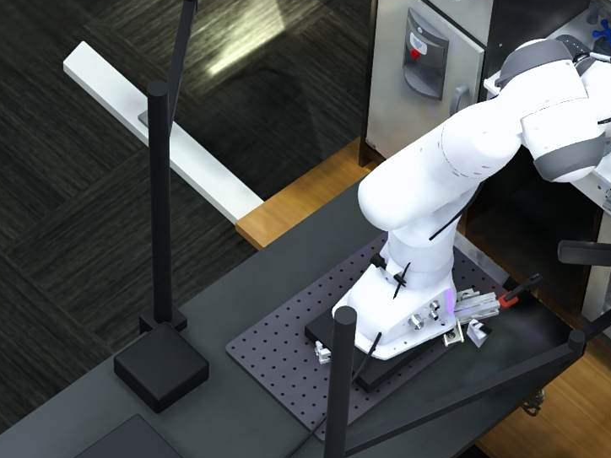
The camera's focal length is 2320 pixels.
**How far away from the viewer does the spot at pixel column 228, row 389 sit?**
Roughly 3.95 m

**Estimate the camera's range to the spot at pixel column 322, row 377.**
Roughly 3.96 m

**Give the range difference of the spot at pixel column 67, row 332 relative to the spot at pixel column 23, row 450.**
Roughly 1.00 m

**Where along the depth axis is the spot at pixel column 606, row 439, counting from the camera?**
Roughly 4.43 m

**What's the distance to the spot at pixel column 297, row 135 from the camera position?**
Roughly 5.21 m

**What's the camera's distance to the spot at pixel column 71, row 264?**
Roughly 4.97 m

